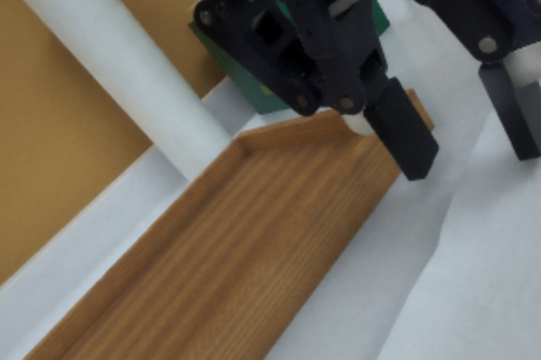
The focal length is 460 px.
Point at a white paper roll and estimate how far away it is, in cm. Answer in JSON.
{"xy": [155, 106], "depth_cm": 39.2}
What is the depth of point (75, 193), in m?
0.446
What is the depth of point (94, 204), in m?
0.442
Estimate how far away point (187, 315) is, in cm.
24.2
